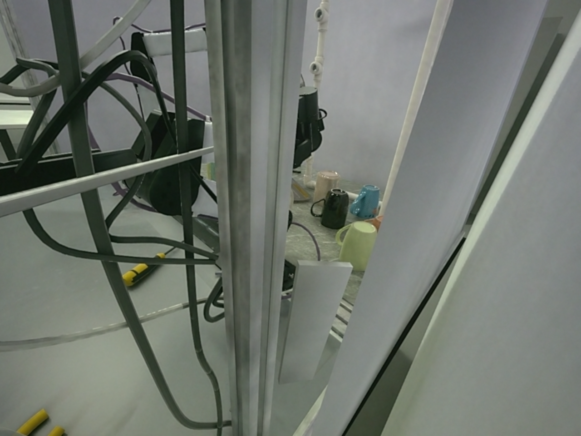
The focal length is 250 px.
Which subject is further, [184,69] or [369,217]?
[369,217]

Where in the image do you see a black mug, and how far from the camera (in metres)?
[329, 214], 0.755 metres

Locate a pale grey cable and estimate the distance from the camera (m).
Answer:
(55, 341), 0.119 m

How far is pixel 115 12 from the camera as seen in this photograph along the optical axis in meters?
0.933

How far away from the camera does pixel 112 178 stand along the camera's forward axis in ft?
0.226

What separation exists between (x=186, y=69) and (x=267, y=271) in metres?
1.331

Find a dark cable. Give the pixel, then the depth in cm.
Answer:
(126,199), 13.0 cm

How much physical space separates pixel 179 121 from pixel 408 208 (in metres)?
0.111

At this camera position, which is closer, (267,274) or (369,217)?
(267,274)

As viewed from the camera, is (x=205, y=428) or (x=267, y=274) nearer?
(x=267, y=274)

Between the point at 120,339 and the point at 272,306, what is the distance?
0.370 metres

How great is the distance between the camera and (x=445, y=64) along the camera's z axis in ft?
0.212

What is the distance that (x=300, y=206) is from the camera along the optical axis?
90.5 centimetres

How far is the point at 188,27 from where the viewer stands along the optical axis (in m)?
0.757

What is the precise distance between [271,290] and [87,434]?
13.17 inches

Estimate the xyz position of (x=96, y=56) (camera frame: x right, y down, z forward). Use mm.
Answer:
(-83, -69, 105)

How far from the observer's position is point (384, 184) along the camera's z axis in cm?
112.0

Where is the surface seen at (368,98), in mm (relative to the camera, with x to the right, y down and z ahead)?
(336, -516, 1064)

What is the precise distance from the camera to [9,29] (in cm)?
71.4

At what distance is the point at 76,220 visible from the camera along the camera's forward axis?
2.254ft
